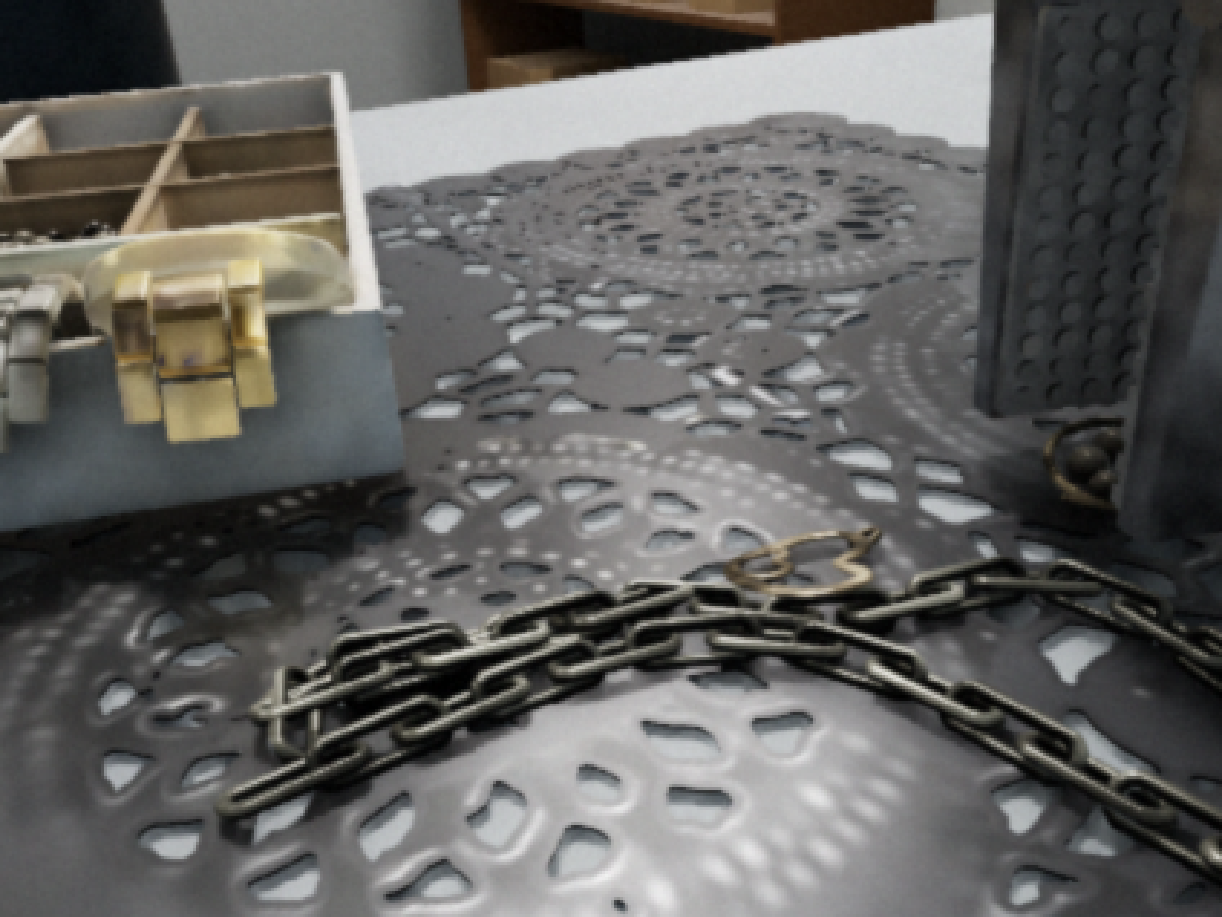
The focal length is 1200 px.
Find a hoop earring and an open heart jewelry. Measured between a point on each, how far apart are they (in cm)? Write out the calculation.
Hoop earring: pixel (1085, 471), depth: about 16.3 cm
Open heart jewelry: pixel (863, 578), depth: about 14.0 cm
Difference in the image plane: about 3.7 cm
Depth difference = 16.3 - 14.0 = 2.3 cm
Total distance = sqrt(difference in the image plane^2 + depth difference^2) = sqrt(3.7^2 + 2.3^2) = 4.4 cm
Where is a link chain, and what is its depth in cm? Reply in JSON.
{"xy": [523, 650], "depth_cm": 13.5}
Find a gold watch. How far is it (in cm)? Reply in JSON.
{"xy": [148, 289], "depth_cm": 14.8}
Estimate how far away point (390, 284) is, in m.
0.263
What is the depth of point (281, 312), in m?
0.166
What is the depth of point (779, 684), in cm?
13.2
